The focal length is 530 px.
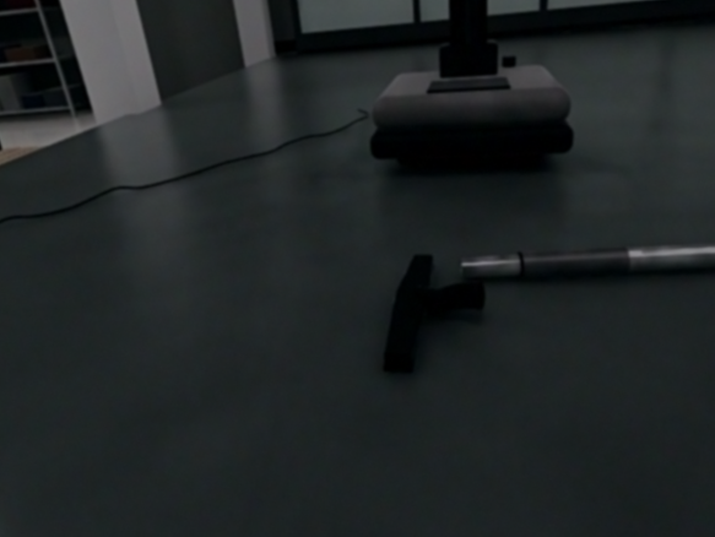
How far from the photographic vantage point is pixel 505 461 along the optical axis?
0.53 m

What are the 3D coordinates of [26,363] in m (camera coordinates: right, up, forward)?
(-0.460, -0.131, 0.761)

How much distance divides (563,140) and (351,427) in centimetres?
93.0

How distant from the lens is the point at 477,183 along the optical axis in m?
1.26

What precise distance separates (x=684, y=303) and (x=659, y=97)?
1533 mm

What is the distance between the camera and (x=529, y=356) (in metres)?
0.67

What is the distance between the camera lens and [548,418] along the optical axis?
0.57 meters

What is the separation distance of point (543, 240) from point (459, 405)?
46.1cm

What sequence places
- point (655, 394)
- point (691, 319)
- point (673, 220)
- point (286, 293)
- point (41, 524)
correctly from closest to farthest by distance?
point (41, 524)
point (655, 394)
point (691, 319)
point (286, 293)
point (673, 220)

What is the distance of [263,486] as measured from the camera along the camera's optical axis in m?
0.53

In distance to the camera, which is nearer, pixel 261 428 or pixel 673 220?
pixel 261 428

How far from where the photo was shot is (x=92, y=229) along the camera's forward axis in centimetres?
121.4

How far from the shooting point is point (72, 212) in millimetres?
1336

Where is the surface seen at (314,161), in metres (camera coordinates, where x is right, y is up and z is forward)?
(-0.125, 0.319, 1.566)

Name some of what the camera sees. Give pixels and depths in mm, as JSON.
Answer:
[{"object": "black floor nozzle", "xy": [397, 351], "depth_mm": 658}]

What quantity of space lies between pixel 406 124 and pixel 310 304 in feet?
2.11

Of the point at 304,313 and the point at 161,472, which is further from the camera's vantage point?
the point at 304,313

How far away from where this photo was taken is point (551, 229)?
3.260 ft
